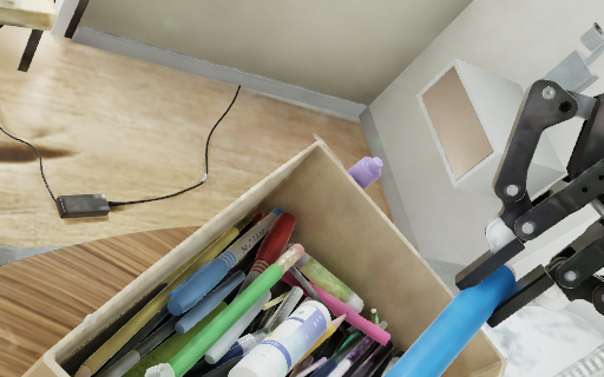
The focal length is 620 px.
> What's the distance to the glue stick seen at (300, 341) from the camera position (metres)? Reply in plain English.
0.37 m, roughly.
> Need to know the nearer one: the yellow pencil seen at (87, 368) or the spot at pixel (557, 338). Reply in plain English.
It's the yellow pencil seen at (87, 368).
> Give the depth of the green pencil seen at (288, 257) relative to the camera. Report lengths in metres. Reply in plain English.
Around 0.41 m.
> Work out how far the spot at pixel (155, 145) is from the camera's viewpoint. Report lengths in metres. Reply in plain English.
Roughly 1.74 m from the viewpoint.
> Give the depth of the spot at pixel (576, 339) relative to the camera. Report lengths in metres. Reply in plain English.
Around 1.29 m.
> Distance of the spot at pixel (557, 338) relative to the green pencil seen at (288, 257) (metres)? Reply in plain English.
roughly 1.03 m
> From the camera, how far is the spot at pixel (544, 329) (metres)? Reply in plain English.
1.26 m or so.
